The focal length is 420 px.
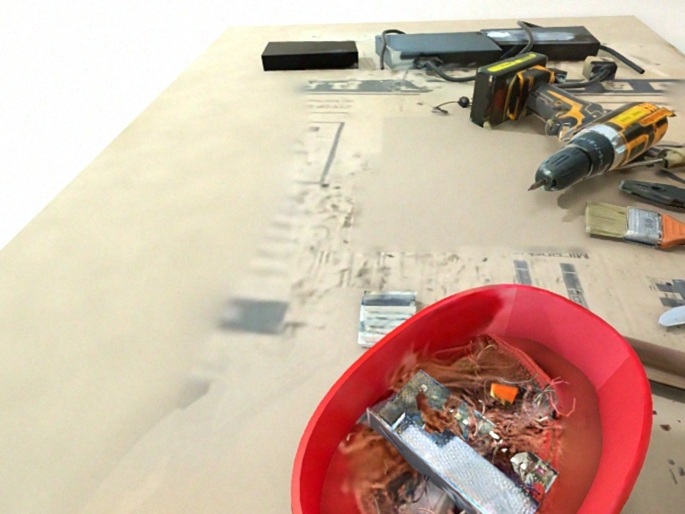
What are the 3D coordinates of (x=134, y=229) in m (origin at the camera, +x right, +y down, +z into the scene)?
(-0.261, -0.034, 0.526)

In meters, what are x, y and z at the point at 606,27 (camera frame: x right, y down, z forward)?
(0.623, -0.541, 0.991)

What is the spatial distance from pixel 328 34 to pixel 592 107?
0.758m

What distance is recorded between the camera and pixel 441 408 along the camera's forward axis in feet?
0.882

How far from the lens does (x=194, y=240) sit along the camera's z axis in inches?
19.78

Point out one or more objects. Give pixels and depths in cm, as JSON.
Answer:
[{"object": "black rectangular block", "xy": [283, 55], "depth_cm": 89.7}, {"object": "red plastic container", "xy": [515, 309], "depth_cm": 30.0}]

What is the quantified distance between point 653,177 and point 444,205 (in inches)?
10.70

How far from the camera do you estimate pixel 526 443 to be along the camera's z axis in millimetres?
247

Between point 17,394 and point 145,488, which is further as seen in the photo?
point 17,394

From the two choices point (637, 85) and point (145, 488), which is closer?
point (145, 488)

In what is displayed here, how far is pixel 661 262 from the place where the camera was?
425 millimetres

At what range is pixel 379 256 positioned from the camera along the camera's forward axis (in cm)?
46.0

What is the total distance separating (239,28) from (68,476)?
4.014 feet

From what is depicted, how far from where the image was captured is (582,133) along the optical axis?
1.688ft

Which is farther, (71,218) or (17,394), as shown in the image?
(71,218)

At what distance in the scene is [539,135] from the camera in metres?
0.633

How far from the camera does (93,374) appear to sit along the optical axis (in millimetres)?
372

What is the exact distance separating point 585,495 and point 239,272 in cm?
35.2
